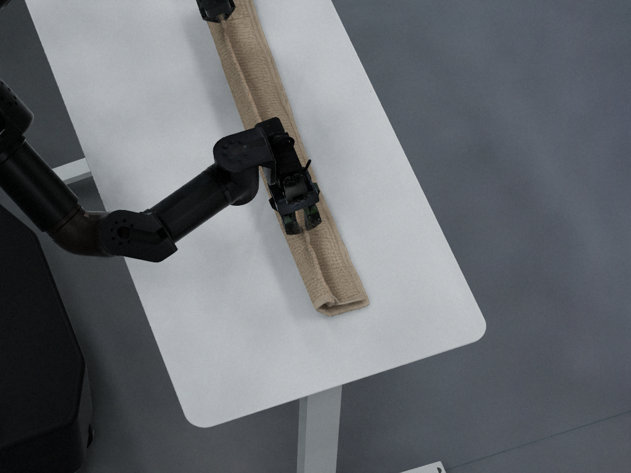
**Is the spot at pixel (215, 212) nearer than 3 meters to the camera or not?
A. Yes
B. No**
B.

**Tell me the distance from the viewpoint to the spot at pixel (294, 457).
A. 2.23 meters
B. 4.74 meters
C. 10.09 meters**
B.

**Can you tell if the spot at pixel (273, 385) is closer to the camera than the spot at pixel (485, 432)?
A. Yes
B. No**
A.

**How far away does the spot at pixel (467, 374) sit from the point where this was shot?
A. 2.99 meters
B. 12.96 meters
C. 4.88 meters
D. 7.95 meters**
C.

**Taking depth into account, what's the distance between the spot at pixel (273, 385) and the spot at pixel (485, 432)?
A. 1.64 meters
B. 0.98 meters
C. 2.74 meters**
B.

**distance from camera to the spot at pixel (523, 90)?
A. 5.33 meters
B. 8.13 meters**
A.

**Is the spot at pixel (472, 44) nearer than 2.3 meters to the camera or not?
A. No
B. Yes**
A.

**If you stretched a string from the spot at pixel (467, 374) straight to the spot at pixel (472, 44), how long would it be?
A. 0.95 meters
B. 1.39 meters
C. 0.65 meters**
A.

